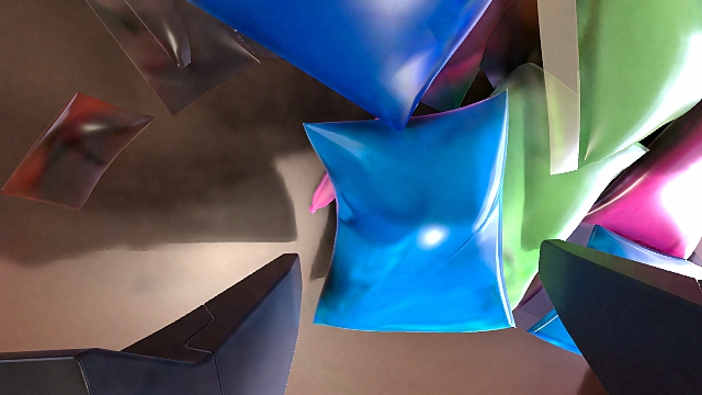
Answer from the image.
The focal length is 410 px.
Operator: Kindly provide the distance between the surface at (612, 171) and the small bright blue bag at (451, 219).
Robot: 55 millimetres.
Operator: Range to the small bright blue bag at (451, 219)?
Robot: 93 millimetres.
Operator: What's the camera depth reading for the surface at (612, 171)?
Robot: 113 millimetres.
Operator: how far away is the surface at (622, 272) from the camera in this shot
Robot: 78 millimetres.
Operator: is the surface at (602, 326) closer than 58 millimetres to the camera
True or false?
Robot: False.
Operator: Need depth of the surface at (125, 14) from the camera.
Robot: 85 millimetres.
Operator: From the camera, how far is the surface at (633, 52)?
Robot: 92 millimetres.
